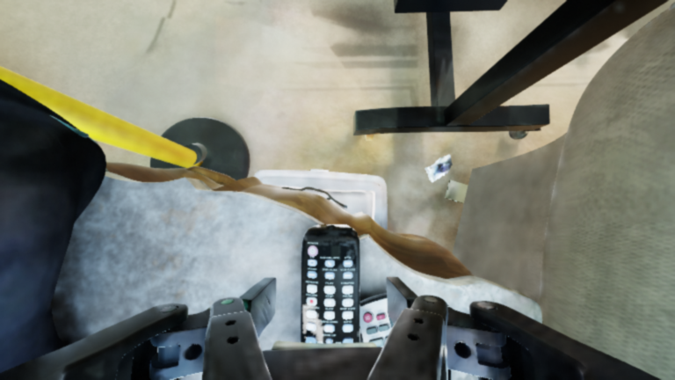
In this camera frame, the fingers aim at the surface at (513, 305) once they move down.
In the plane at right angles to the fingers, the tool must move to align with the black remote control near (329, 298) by 0.003m to the left and 0.015m down.
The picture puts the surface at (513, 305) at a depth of 0.186m.
